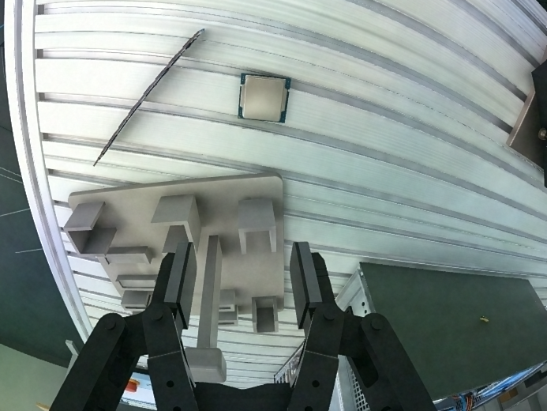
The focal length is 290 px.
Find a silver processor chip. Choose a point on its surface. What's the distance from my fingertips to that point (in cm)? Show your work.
Where the fingertips would meet: at (243, 260), depth: about 14.3 cm
Silver processor chip: at (268, 103), depth: about 21.1 cm
Forward = object depth - fingertip depth = 21.1 - 14.3 = 6.8 cm
Right of the fingertips: about 1.9 cm
Down from the fingertips: about -10.5 cm
Straight-line distance = sqrt(forward^2 + right^2 + down^2) = sqrt(6.8^2 + 1.9^2 + (-10.5)^2) = 12.7 cm
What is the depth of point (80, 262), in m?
0.336
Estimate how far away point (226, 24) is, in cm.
17.8
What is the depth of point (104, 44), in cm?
18.2
